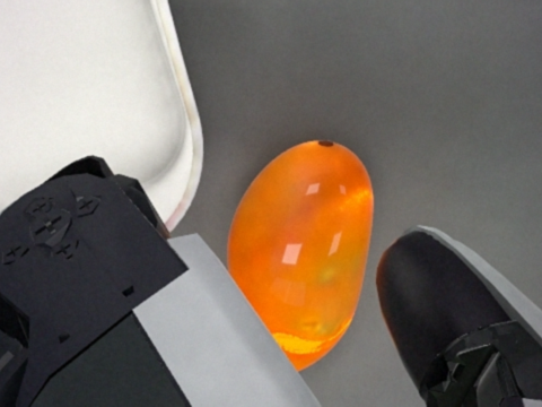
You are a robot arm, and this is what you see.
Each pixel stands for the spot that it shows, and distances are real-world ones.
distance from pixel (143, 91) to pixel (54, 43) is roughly 1.7 inches
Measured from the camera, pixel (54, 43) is 9.2 inches away.
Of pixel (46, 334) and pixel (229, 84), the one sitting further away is pixel (229, 84).
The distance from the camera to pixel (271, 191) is 8.5 inches.
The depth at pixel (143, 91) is 9.6 inches.
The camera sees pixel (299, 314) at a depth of 8.8 inches.
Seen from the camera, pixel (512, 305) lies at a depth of 4.1 inches.
